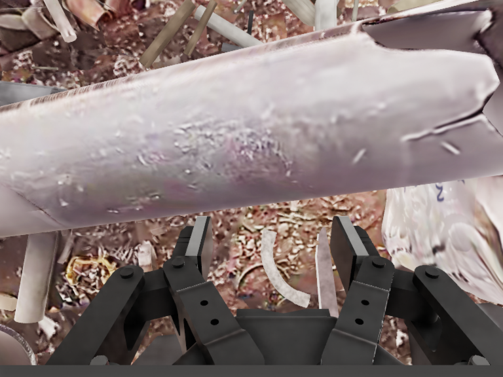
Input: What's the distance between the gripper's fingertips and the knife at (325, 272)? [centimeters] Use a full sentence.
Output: The knife at (325, 272) sits 44.9 centimeters from the gripper's fingertips.
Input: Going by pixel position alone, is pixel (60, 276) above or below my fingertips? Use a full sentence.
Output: In the 2D image, pixel (60, 276) is below the fingertips.
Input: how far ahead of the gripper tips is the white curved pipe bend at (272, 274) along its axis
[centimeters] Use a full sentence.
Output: Moving straight along its axis, the tool tip reaches the level of the white curved pipe bend at (272, 274) after 32.3 centimeters.
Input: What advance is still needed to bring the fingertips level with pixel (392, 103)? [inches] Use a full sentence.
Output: Looking down the gripper's axis, the fingertips are behind pixel (392, 103) by 1.4 inches.
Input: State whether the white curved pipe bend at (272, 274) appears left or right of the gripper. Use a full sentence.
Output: The white curved pipe bend at (272, 274) lies to the gripper's right.
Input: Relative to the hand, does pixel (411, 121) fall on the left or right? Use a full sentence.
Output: From the hand's current position, pixel (411, 121) is to the right.
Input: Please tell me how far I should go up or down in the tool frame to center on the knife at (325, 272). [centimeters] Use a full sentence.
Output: The gripper's vertical error to the knife at (325, 272), expressed in its own frame, is 28.0 centimeters down.
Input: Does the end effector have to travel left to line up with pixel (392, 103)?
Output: no
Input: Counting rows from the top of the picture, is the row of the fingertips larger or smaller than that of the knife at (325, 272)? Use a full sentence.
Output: The row number is smaller for the fingertips.
